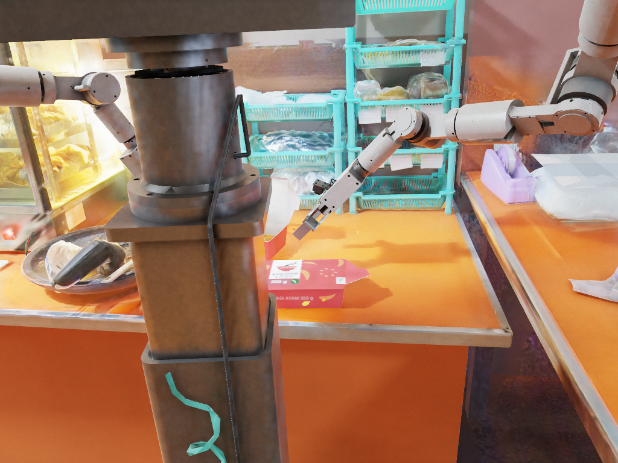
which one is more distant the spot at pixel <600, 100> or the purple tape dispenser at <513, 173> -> The purple tape dispenser at <513, 173>, by depth.
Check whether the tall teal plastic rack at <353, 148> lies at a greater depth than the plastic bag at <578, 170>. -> yes
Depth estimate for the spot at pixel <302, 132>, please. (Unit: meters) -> 1.468 m from the camera.
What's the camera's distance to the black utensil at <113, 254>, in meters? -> It's 1.073 m away.
